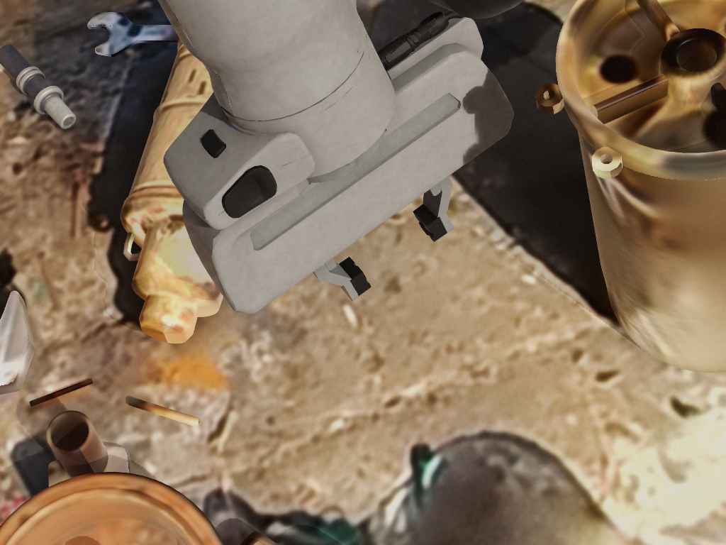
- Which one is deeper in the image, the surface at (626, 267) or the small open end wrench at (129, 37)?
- It would be the small open end wrench at (129, 37).
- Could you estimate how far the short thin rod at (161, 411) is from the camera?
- 954 millimetres, roughly.
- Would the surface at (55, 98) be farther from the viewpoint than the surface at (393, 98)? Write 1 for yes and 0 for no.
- 1
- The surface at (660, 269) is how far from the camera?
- I'd say 848 millimetres.
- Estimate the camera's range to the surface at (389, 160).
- Roughly 845 millimetres from the viewpoint.
